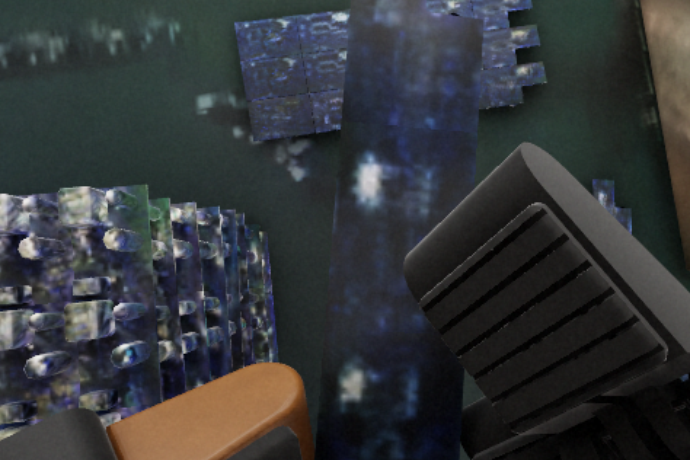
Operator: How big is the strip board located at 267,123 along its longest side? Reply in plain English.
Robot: At its longest, the strip board located at 267,123 measures roughly 4.1 centimeters.
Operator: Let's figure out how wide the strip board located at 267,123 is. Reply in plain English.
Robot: The strip board located at 267,123 is roughly 2.8 centimeters across.
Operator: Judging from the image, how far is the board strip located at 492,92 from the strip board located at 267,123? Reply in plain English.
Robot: A straight line from the board strip located at 492,92 to the strip board located at 267,123 would be 15.4 centimeters long.
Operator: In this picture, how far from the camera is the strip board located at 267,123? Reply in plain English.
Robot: The strip board located at 267,123 is at a depth of 29.2 centimeters.
